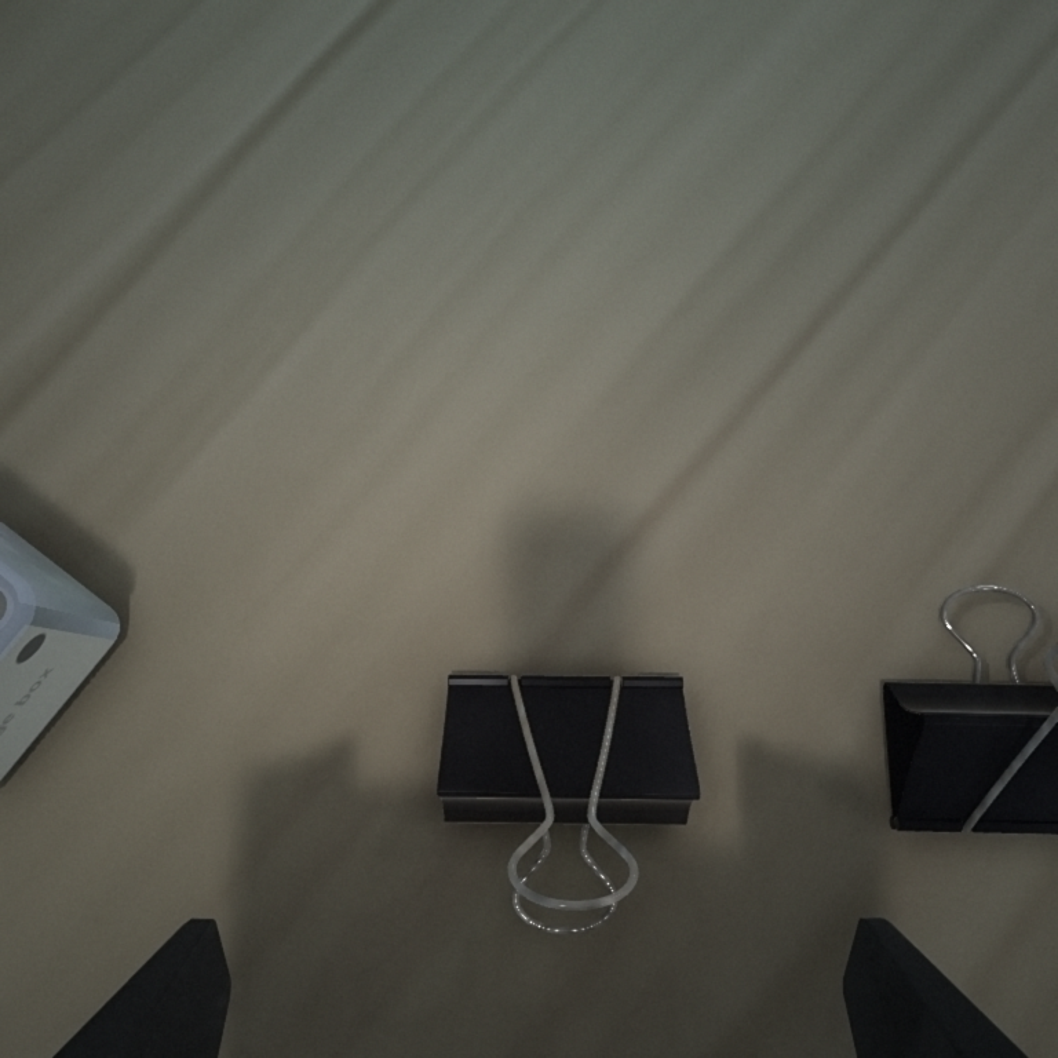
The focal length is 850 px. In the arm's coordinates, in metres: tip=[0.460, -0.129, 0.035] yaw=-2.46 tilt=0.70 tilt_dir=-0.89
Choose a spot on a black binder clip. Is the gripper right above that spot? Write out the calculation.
Black binder clip: pixel (535, 743)
Where the gripper would land: (536, 900)
Gap right in the image ≈ 0.000 m
Gap up in the image ≈ 0.023 m
Image right, in the arm's axes = (cos(yaw), sin(yaw)) = (cos(-2.46), sin(-2.46)) = (-0.777, -0.630)
Image up, in the arm's axes = (-sin(yaw), cos(yaw)) = (0.630, -0.777)
Move = gap right · image right + gap up · image up = 0.000 · (-0.777, -0.630) + 0.023 · (0.630, -0.777) = (0.014, -0.018) m
New position = tip + move = (0.460, -0.129) + (0.014, -0.018) = (0.474, -0.147) m
Distance to move = √(0.014² + (-0.018)²) = 0.023 m
Lined up (within 0.02 m)? 0.023 ≥ 0.02, so no
